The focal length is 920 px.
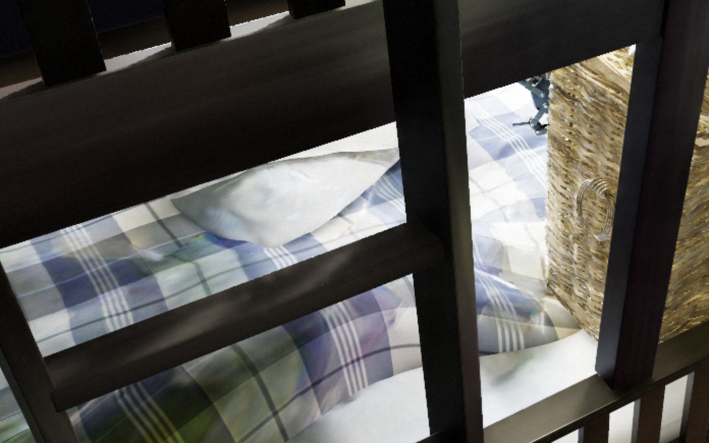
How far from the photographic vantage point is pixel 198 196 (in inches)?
71.94

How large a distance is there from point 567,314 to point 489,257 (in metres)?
0.173

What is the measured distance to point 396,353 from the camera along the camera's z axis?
153.7cm

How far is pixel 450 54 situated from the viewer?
2.242 ft

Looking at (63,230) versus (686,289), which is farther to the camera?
(63,230)

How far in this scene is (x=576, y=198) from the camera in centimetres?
141.3

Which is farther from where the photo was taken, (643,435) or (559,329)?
(559,329)

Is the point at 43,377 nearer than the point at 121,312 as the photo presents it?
Yes

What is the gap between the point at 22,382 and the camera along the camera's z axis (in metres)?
0.668

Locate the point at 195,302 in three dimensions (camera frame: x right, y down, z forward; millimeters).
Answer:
(-131, 67, 753)

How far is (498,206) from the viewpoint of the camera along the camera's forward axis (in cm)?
184.1

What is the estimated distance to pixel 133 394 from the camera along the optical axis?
137.6cm

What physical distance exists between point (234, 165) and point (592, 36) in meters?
0.375

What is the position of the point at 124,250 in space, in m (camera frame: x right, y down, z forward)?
(-0.438, 0.054, 1.749)

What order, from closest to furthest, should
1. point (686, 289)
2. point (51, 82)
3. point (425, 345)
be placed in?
point (51, 82) < point (425, 345) < point (686, 289)

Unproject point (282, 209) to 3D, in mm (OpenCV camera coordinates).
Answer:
(-135, -23, 1728)

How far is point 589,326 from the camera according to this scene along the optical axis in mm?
1555

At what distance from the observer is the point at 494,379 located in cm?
152.1

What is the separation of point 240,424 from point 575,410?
50.2cm

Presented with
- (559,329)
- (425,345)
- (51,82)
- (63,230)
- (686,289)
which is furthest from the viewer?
(63,230)

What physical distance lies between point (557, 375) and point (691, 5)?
769mm

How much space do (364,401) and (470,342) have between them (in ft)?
2.227

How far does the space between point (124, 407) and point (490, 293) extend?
25.10 inches
